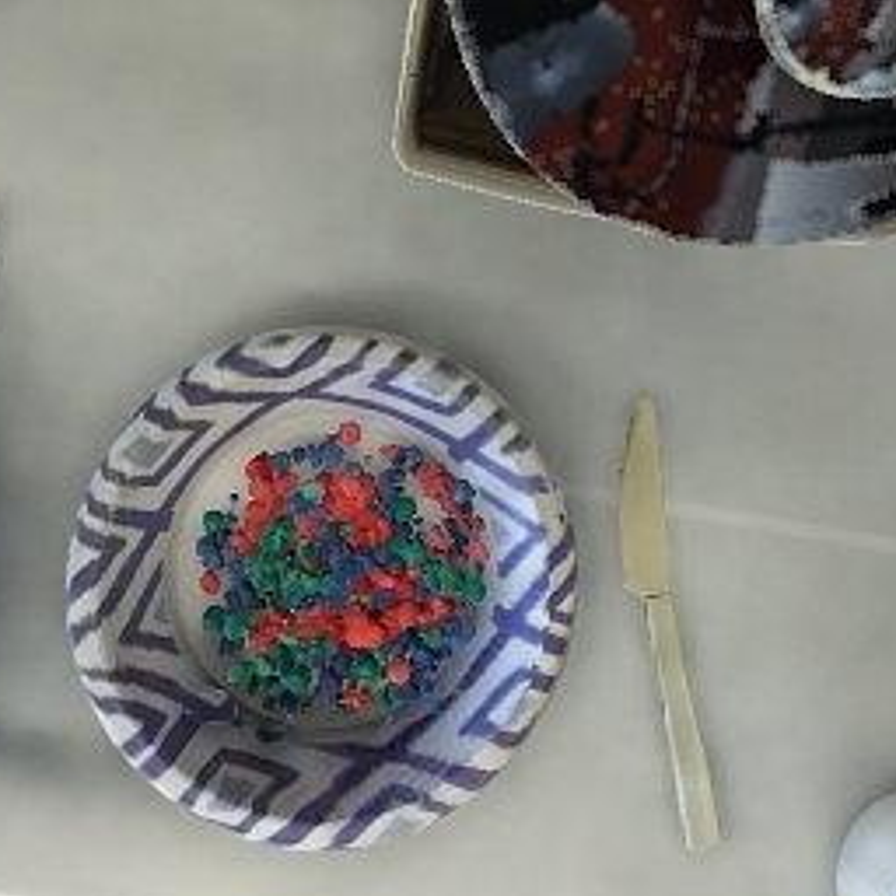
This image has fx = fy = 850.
(1) Edge to edge, how wide is the purple patterned paper bowl at (173, 449)? Use a full sentence.
Solution: The breadth of the purple patterned paper bowl at (173, 449) is about 14.6 centimetres.
